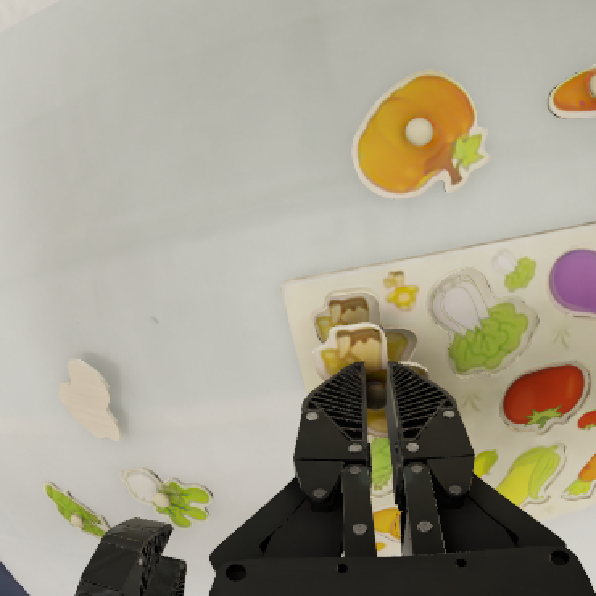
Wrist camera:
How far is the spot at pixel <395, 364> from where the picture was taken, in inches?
7.6
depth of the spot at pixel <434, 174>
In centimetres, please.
20.3
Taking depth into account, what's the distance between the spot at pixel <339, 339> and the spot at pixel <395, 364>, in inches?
1.1
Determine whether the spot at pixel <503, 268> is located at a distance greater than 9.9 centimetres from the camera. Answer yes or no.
yes
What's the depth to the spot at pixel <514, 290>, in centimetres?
21.5
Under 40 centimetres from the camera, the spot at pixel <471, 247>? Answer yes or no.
yes
